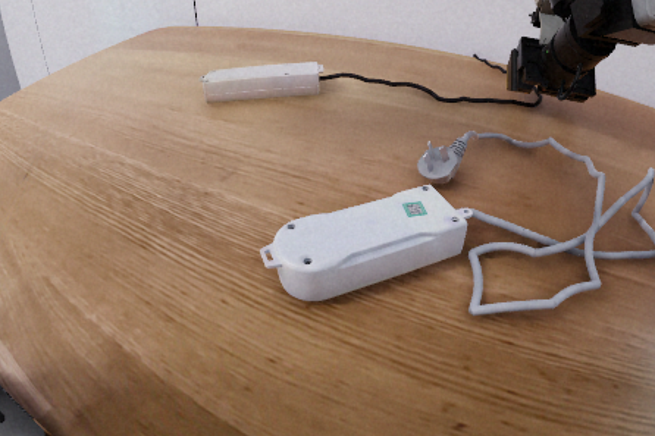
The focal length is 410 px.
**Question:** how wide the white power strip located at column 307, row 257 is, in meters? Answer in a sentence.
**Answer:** I'd estimate 0.055 m.

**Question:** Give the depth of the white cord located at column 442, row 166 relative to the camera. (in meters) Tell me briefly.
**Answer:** 0.348 m, roughly.

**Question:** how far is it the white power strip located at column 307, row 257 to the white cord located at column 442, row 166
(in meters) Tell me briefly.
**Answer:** About 0.160 m apart.

